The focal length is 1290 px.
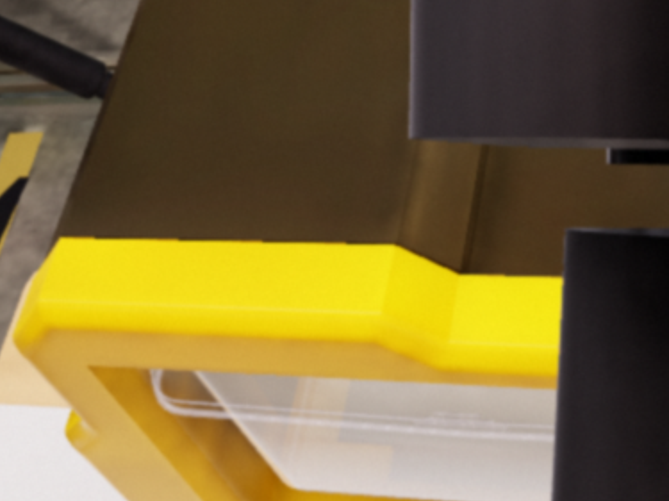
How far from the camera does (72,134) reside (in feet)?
5.16

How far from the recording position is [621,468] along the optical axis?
0.07 m

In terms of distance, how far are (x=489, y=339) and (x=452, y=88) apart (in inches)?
5.93

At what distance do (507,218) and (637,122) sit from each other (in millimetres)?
168

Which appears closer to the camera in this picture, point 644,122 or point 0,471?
point 644,122

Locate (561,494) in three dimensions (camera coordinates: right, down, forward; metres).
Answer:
(0.012, 0.013, 0.068)

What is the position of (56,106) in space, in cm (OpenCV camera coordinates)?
(-34.2, -17.8, 160.8)

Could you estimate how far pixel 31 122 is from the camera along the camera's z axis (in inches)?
63.13

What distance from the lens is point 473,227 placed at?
212 mm

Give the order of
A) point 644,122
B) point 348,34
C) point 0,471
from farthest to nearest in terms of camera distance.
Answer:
1. point 0,471
2. point 348,34
3. point 644,122

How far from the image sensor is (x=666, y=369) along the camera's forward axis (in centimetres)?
6.4

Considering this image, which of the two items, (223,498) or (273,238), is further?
(223,498)

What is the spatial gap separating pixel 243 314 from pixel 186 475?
2.80 inches

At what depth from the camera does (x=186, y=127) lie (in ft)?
0.74

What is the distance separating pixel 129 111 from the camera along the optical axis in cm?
23.1

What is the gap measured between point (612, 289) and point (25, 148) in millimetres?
1567

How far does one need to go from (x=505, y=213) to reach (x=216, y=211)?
0.157ft

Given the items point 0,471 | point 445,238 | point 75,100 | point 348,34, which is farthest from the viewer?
point 75,100

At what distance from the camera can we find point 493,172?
220 millimetres

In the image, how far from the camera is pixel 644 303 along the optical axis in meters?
0.06

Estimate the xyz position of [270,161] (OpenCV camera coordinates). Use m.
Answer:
(-0.011, -0.015, 0.216)

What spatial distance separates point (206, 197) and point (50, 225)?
1320 millimetres

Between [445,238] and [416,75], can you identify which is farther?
[445,238]
